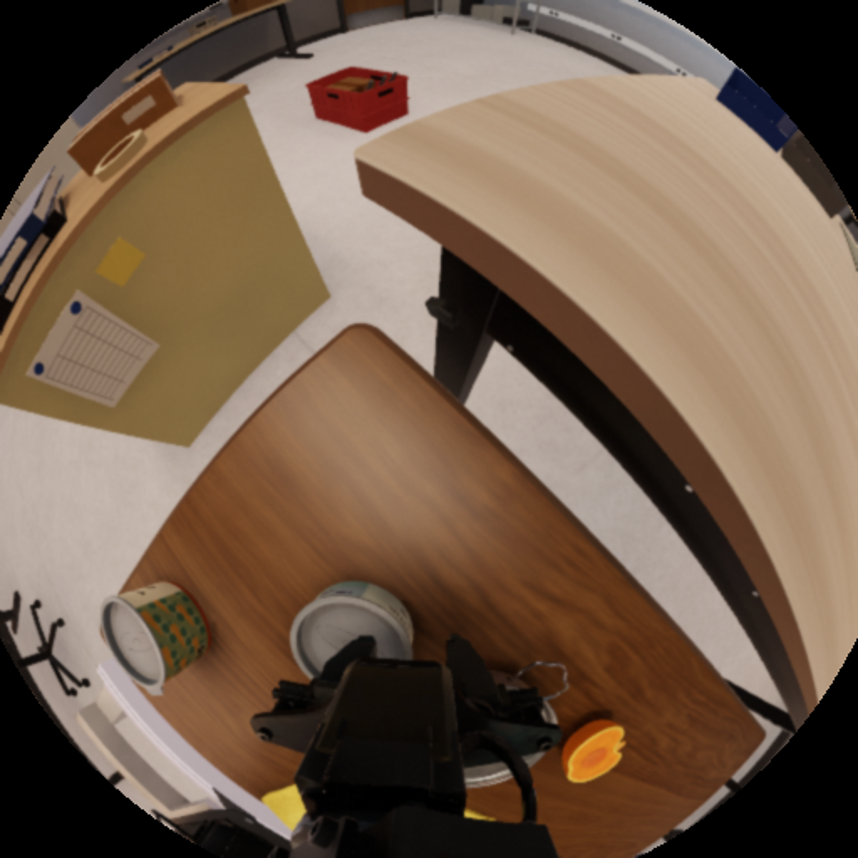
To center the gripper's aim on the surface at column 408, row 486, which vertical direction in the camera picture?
The gripper should go up.
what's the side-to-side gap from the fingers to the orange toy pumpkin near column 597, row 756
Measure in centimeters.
12.4 centimeters right or so.
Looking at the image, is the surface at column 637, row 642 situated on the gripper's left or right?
Easy: right.
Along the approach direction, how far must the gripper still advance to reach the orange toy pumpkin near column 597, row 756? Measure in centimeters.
Around 1.1 centimeters forward.
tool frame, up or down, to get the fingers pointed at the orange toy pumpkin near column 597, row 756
Shift down.
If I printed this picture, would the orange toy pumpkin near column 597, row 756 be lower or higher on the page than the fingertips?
In the picture, the orange toy pumpkin near column 597, row 756 appears lower than the fingertips.
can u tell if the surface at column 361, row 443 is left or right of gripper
My answer: left.
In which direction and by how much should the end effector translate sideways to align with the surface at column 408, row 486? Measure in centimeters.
I'd say 0.4 centimeters left.
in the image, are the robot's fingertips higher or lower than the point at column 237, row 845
The robot's fingertips are higher in the image.
